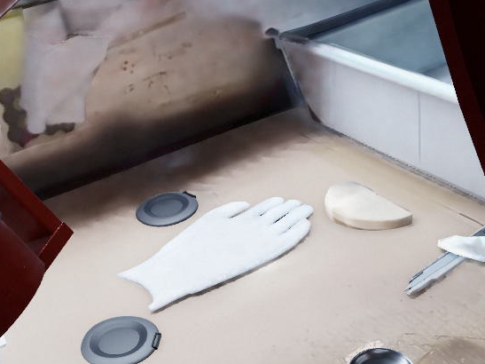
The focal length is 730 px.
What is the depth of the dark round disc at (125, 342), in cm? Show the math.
Actual size: about 6.6 cm
Edges: (81, 342), (159, 342)
Apparent size = 159 - 81 = 78 px
Distance = focal length * actual size / apparent size = 730 * 6.6 / 78 = 61.8 cm
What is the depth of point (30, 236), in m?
0.32
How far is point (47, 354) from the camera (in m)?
0.60
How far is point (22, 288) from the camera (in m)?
0.27
